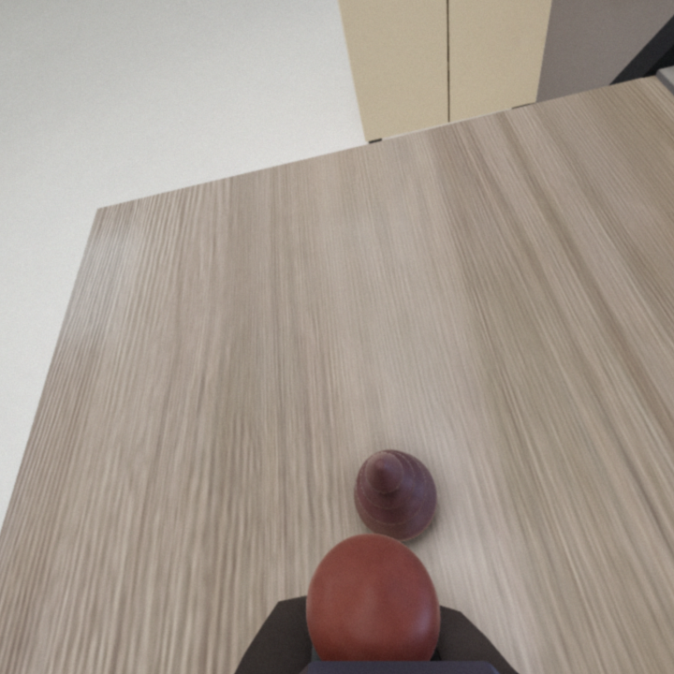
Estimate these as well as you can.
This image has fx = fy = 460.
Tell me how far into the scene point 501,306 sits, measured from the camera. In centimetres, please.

roughly 23.6 centimetres

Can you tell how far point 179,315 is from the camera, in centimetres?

roughly 27.8 centimetres

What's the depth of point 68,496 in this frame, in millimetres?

roughly 236 millimetres

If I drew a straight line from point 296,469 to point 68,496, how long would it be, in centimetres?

roughly 11.6 centimetres

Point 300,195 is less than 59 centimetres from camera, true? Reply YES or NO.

YES

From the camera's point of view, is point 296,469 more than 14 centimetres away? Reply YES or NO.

YES

